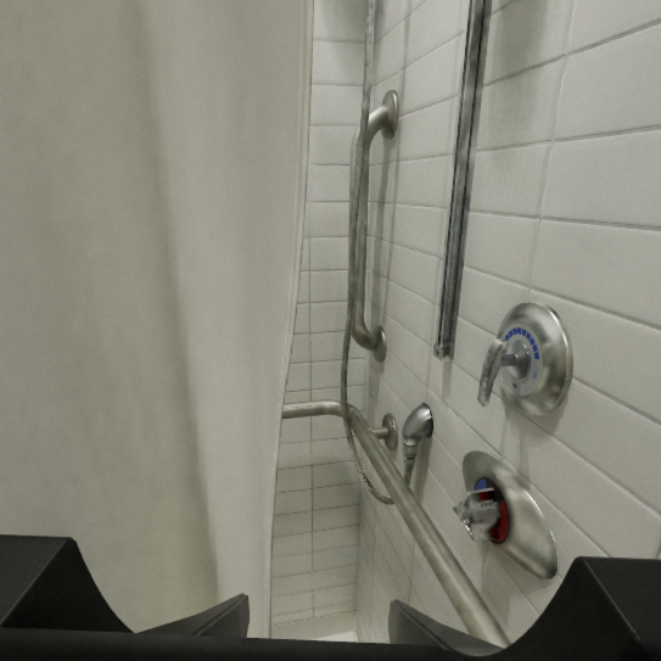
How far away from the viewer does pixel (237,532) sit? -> Approximately 26.9 centimeters.
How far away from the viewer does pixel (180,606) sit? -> Approximately 24.8 centimeters.
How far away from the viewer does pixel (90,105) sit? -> Approximately 16.7 centimeters.
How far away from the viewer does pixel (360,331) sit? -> Approximately 102.4 centimeters.
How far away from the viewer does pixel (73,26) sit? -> Approximately 15.8 centimeters.
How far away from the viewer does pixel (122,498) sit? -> Approximately 18.5 centimeters.
